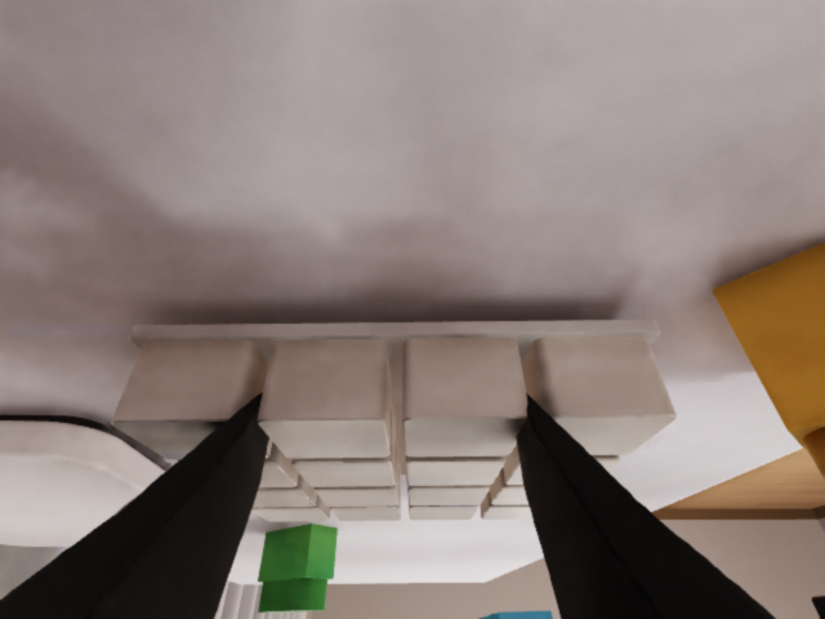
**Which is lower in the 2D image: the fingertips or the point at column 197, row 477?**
In the 2D image, the point at column 197, row 477 appears lower than the fingertips.

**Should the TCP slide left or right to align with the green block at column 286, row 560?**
Should be left.

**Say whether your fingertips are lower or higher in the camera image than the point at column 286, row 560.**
In the camera image, the fingertips appear higher than the point at column 286, row 560.

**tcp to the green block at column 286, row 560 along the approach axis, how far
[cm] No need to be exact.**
11 cm from the fingertips.

